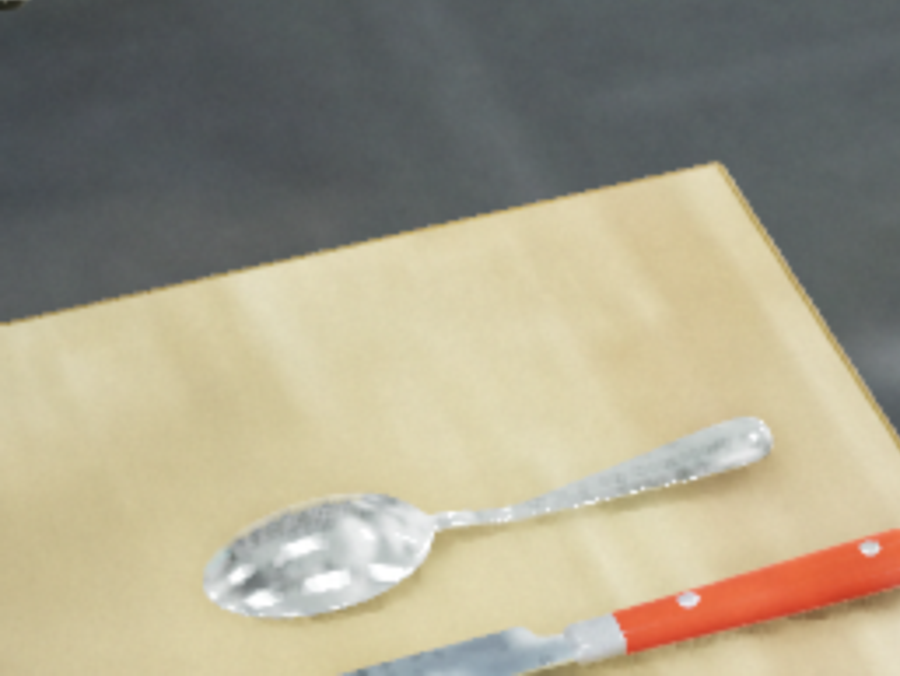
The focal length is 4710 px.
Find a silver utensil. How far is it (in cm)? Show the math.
Location: (271, 576)
Edge pixels: (203, 588), (766, 427)
Size in the image = sqrt((766 - 203)^2 + (588 - 427)^2) = 586 px
True size: about 15.6 cm
Depth = focal length * true size / size in the image = 4710 * 15.6 / 586 = 125.4 cm
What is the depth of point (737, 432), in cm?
126.0
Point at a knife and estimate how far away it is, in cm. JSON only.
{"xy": [740, 593], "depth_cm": 120.7}
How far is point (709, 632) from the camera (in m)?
1.20
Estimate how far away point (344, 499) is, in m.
1.23
